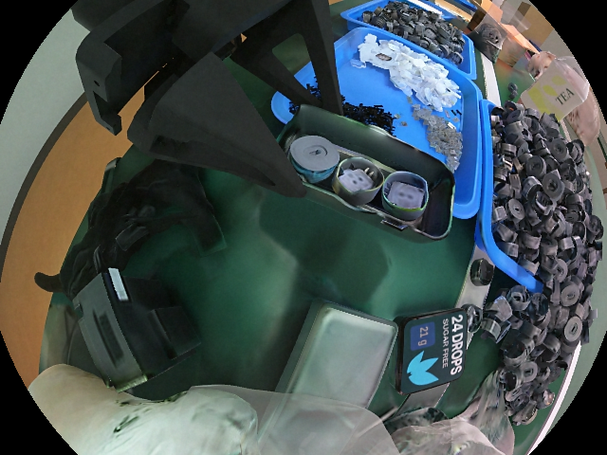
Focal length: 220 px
Question: What depth does the camera see the round housing at (362, 184) at? Use centimetres.
Answer: 12.0 cm.

Question: What's the spatial distance between the round housing at (362, 184) and pixel (106, 201)? Use centimetres.
Answer: 21.5 cm.

Question: If you measured from the camera, how much farther would pixel (409, 109) be than pixel (106, 201)? Use centimetres.
Answer: 7.8 cm.

Question: Depth-wise, how much farther is pixel (399, 133) than pixel (413, 372)? Use centimetres.
Answer: 8.2 cm.

